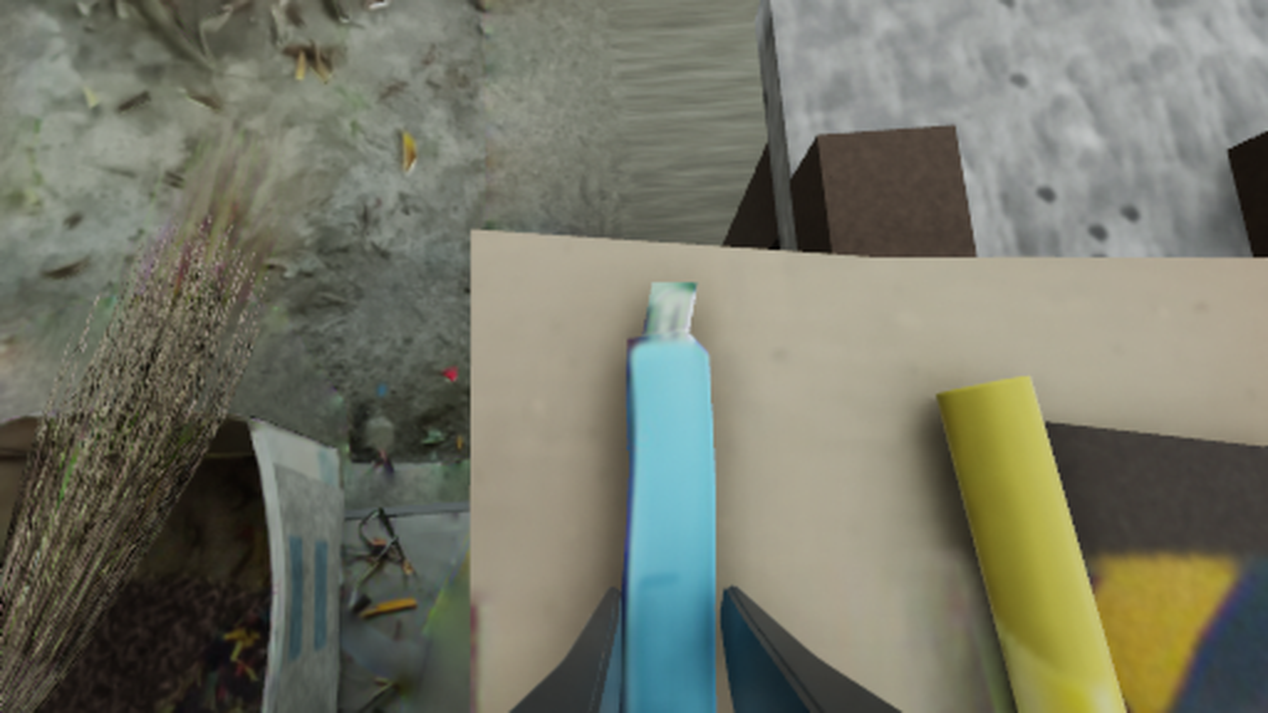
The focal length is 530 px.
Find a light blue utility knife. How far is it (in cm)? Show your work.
Position in the image: (687, 659)
Edge pixels: (627, 497), (715, 497)
Span in pixels = 715 - 627 = 88 px
True span ~ 1.9 cm
Distance from the camera = focal length * true span / span in pixels = 530 * 1.9 / 88 = 11.4 cm
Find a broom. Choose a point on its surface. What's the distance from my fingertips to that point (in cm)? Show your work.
Where the fingertips would meet: at (666, 600), depth ~ 11.5 cm
Broom: at (97, 538), depth ~ 64.7 cm
Ahead = object depth - fingertip depth = 64.7 - 11.5 = 53.2 cm
Right of the fingertips ~ -65.6 cm
Down from the fingertips ~ 16.8 cm
Straight-line distance = sqrt(ahead**2 + right**2 + down**2) = sqrt(53.2**2 + (-65.6)**2 + 16.8**2) = 86.1 cm
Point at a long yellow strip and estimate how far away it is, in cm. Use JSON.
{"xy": [989, 451], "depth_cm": 11.1}
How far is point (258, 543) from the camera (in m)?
0.83
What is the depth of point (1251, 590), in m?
0.12
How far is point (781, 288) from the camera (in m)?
0.13
